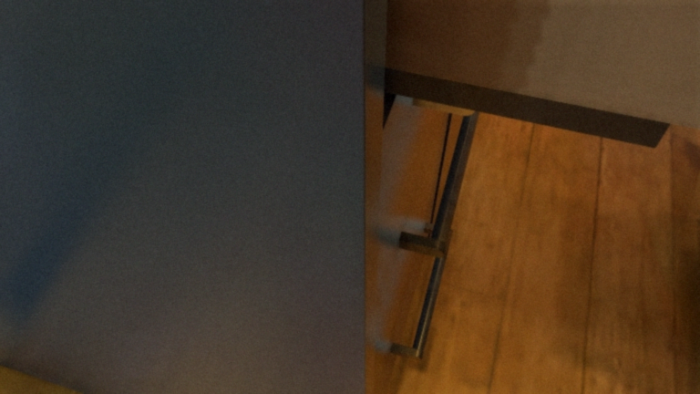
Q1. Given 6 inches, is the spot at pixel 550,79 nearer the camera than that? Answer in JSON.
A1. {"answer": false}

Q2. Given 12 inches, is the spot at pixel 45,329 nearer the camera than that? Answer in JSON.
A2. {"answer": false}

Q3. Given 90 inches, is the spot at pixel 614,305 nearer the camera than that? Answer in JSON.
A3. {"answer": true}

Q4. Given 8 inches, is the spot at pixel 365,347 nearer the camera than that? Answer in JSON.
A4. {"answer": false}

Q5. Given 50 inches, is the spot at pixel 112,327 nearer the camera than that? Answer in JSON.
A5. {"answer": true}

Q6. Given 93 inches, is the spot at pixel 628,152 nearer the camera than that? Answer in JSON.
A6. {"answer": true}

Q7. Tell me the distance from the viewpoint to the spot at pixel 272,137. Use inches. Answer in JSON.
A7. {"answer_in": 8.6}

